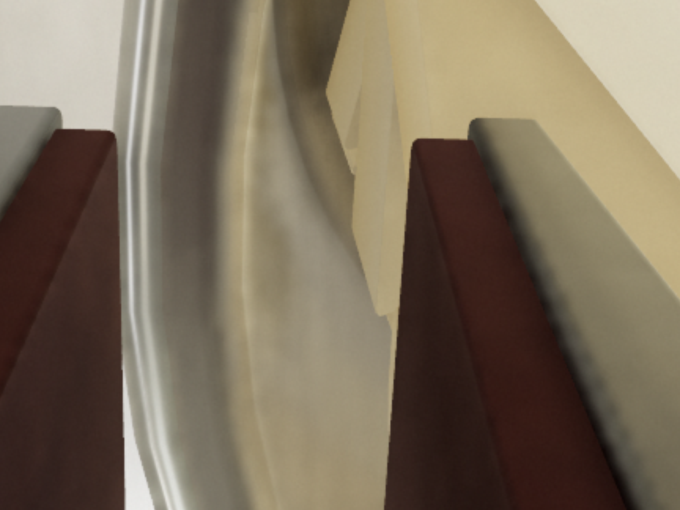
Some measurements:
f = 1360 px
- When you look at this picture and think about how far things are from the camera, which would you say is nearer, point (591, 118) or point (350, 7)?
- point (591, 118)
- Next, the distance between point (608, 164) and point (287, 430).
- around 3.5 cm
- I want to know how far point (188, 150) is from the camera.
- around 8.3 cm
